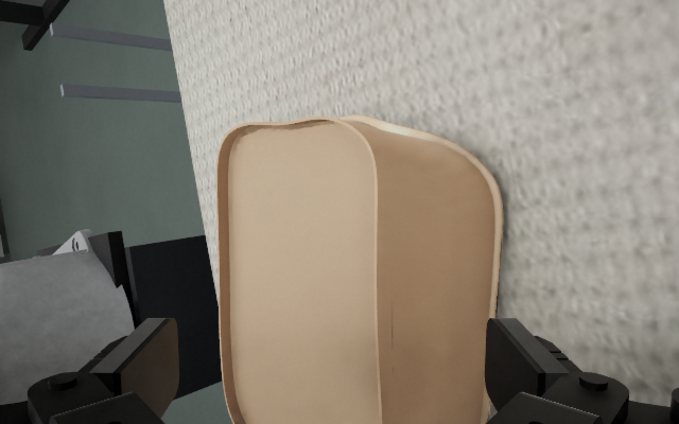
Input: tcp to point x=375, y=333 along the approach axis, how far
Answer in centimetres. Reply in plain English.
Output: Estimated 3 cm.
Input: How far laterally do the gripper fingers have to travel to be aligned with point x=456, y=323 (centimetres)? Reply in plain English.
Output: 5 cm to the right, approximately.
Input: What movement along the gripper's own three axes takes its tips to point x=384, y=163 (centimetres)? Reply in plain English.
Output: It's 2 cm to the right, 5 cm up and 3 cm forward.
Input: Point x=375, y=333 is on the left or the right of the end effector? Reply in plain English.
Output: Point x=375, y=333? right.
